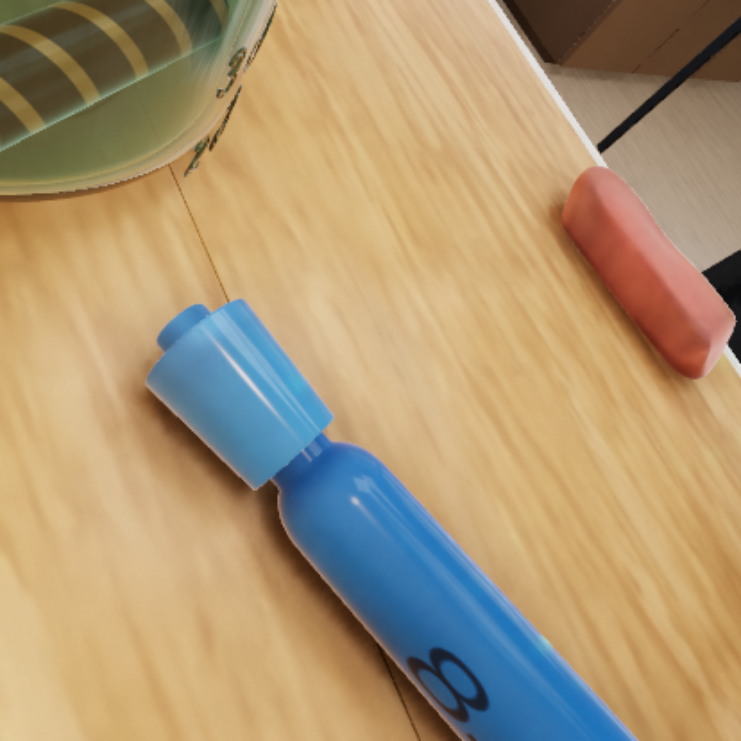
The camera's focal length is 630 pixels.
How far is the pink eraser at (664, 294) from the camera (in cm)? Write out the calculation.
Physical size ≈ 5.4 cm
Edge pixels: (574, 184), (717, 359)
Size in the image = √((717 - 574)² + (359 - 184)²) = 226 px
Depth = focal length × physical size / size in the image = 630 × 5.4 / 226 = 15.1 cm
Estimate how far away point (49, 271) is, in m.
0.10
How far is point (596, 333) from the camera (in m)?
0.15
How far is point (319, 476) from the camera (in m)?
0.08
